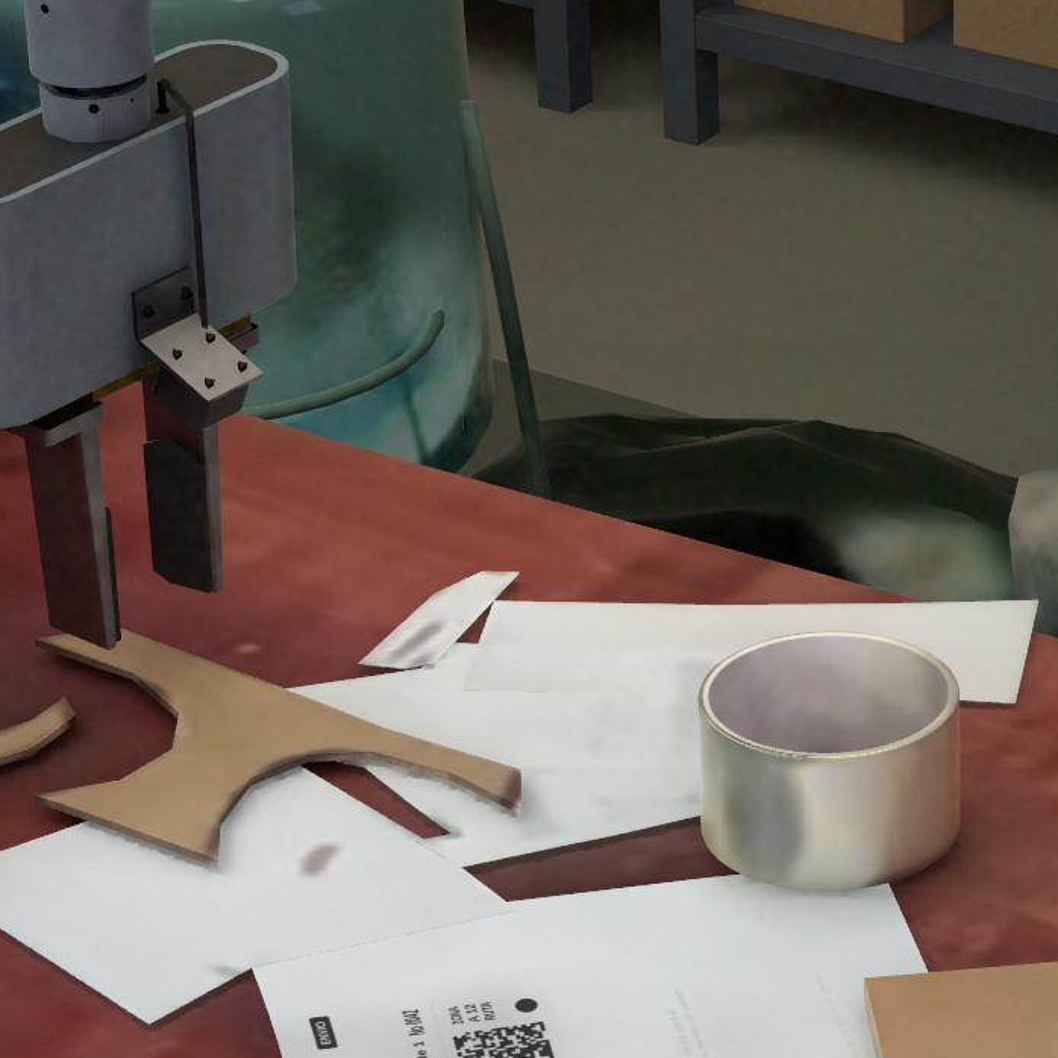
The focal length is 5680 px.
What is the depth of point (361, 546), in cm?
209.3
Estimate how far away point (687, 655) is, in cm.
200.5
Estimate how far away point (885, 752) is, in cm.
184.4
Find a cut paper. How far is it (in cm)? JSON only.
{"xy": [369, 888], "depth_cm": 187.1}
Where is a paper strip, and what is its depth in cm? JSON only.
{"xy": [405, 649], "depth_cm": 201.4}
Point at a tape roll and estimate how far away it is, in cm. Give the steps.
Location: (858, 764)
Edge pixels: (700, 760), (959, 760)
Span in pixels = 959 - 700 = 259 px
Actual span ≈ 8.5 cm
Depth = focal length * actual span / span in pixels = 5680 * 8.5 / 259 = 186.4 cm
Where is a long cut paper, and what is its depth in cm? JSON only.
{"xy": [522, 649], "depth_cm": 201.3}
